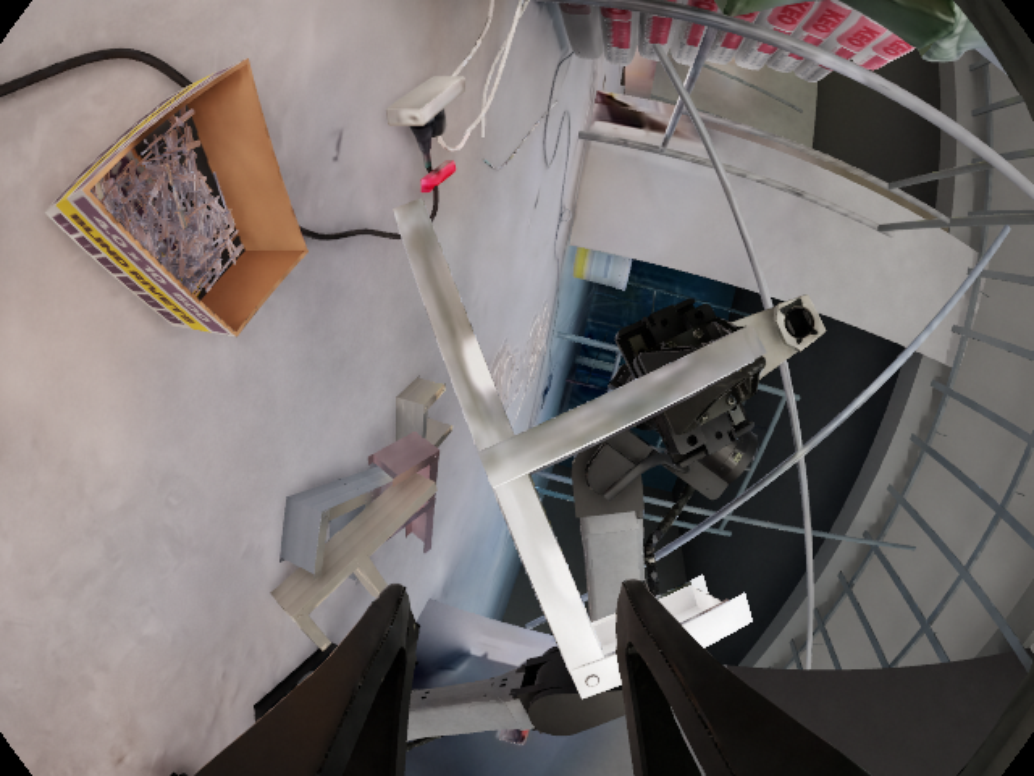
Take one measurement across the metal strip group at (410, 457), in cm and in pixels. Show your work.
Real size ~ 9.3 cm
Endpoints: (368, 461), (439, 456)
Apparent size = sqrt((439 - 368)**2 + (461 - 456)**2) = 71 px
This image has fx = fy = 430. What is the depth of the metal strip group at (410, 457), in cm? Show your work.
Depth = focal length * real size / apparent size = 430 * 9.3 / 71 = 56.3 cm
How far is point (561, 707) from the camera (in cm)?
33.0
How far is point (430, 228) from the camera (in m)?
0.193
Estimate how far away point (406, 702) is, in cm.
7.4
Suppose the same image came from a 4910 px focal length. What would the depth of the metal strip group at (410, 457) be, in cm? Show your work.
Depth = focal length * real size / apparent size = 4910 * 9.3 / 71 = 643.1 cm
